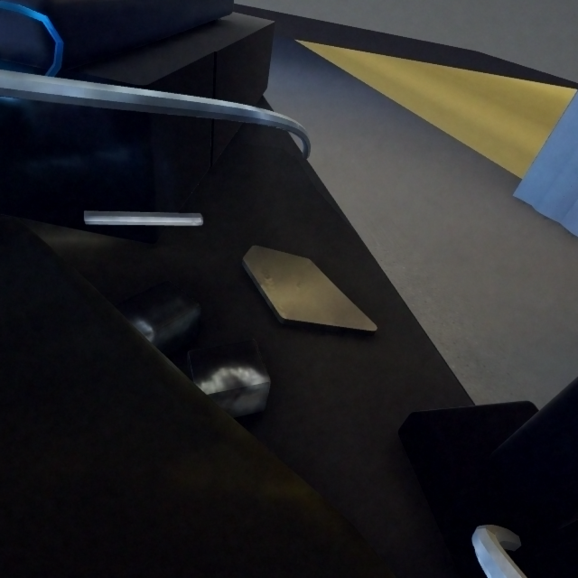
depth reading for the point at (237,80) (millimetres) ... 307
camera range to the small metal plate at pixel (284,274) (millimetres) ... 193
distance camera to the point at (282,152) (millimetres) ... 341
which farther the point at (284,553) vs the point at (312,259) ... point at (312,259)
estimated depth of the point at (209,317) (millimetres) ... 166
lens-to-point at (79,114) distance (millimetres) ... 155
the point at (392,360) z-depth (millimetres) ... 165
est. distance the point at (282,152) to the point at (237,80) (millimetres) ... 69
